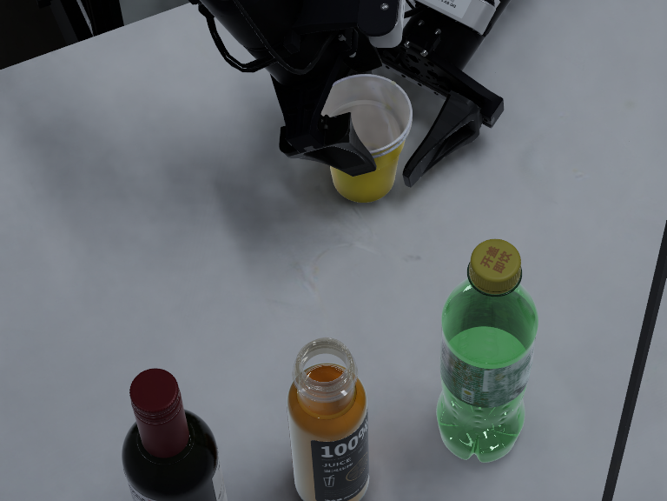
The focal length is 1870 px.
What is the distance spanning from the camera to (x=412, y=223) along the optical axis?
1.437 meters

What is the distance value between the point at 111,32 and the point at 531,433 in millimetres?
489

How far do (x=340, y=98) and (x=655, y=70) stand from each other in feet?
0.889

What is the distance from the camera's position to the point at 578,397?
4.461 ft

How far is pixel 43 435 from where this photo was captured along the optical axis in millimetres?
1356

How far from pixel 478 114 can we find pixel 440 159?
4.8 cm

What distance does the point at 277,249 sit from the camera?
142.9cm

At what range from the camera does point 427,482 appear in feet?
4.362

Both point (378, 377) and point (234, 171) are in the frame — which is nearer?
point (378, 377)

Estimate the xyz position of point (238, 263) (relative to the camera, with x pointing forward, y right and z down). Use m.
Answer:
(1.424, -0.072, 0.010)

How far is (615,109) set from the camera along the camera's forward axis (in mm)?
1486

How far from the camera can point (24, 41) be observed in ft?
8.097

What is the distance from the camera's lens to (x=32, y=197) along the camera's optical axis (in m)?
1.459

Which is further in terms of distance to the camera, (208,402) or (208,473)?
(208,402)

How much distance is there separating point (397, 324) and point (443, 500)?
5.67 inches

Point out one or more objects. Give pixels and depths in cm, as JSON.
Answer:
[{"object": "orange juice bottle", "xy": [326, 438], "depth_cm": 121.1}, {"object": "green plastic soda bottle", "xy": [481, 402], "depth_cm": 124.3}, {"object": "dark wine bottle", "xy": [170, 455], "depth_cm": 115.7}]

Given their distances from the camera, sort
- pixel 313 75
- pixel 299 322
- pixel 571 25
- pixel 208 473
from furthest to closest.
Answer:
pixel 571 25 → pixel 299 322 → pixel 313 75 → pixel 208 473

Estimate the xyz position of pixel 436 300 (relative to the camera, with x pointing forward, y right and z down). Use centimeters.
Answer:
(140.3, 7.7, 3.8)
